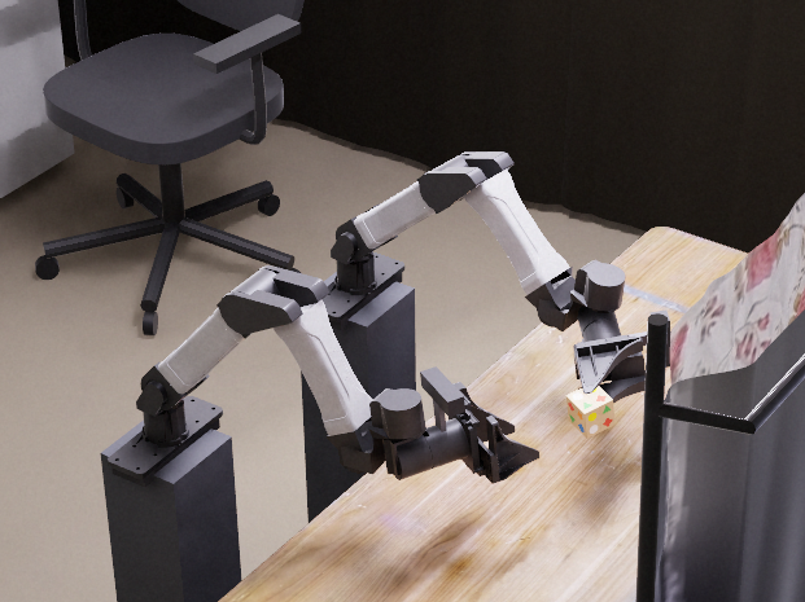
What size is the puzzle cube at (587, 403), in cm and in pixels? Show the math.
Real size ≈ 6.8 cm
Edge pixels: (580, 388), (601, 430)
Size in pixels = √((601 - 580)² + (430 - 388)²) = 47 px
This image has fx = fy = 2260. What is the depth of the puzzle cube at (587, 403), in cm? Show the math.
Distance = focal length · real size / size in pixels = 2260 · 6.8 / 47 = 327.0 cm
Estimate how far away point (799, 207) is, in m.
2.39
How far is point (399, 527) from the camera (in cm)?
325.6
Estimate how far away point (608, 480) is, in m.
3.35
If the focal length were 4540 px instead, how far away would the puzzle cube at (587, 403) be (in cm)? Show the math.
Distance = focal length · real size / size in pixels = 4540 · 6.8 / 47 = 656.9 cm
